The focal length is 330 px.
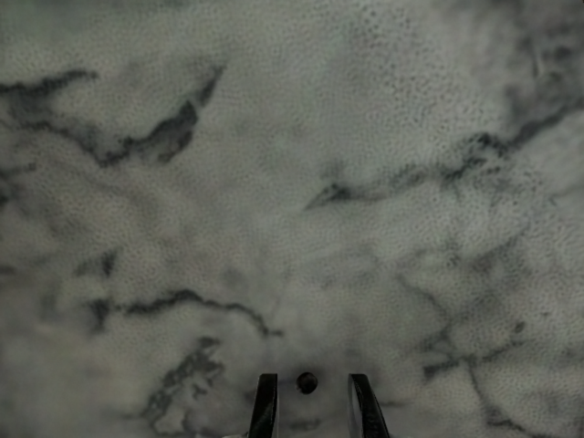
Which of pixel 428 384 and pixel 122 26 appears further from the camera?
pixel 428 384

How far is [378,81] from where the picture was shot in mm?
118

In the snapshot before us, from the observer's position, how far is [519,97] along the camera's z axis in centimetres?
11.9

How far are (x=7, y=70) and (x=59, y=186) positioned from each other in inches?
1.68

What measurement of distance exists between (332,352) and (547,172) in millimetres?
108

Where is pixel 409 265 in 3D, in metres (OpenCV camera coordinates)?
(0.046, 0.018, 0.132)

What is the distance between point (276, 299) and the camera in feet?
0.442

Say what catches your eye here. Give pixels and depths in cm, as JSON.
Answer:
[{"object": "coffee bean", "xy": [305, 381], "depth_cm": 13.7}]

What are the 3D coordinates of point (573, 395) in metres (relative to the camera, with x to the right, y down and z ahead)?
(0.121, 0.076, 0.144)

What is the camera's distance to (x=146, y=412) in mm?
145

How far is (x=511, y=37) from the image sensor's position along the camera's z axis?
0.116m

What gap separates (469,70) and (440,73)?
0.010m

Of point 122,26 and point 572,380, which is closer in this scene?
point 122,26

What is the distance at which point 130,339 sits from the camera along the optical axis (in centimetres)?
13.8

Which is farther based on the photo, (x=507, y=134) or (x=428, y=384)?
(x=428, y=384)

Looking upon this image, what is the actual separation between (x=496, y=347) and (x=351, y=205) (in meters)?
0.086

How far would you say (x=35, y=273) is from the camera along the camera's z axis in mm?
133

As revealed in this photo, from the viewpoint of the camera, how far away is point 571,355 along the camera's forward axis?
0.458 ft
